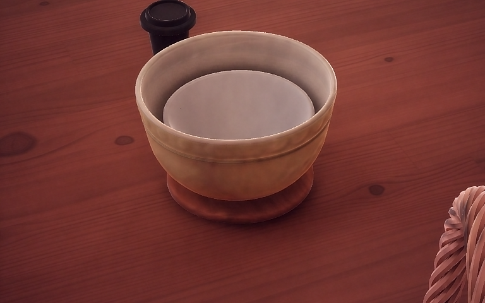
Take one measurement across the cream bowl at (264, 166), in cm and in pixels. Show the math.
Actual span ≈ 10.6 cm
Edges: (140, 115), (331, 115)
Span in pixels = 331 - 140 = 191 px
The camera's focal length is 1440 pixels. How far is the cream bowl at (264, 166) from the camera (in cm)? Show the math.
Depth = focal length · actual span / span in pixels = 1440 · 10.6 / 191 = 79.9 cm
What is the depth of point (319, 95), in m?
0.85
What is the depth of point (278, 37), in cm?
86.4
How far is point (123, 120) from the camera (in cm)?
91.8
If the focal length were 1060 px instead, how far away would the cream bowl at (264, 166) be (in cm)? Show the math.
Depth = focal length · actual span / span in pixels = 1060 · 10.6 / 191 = 58.8 cm
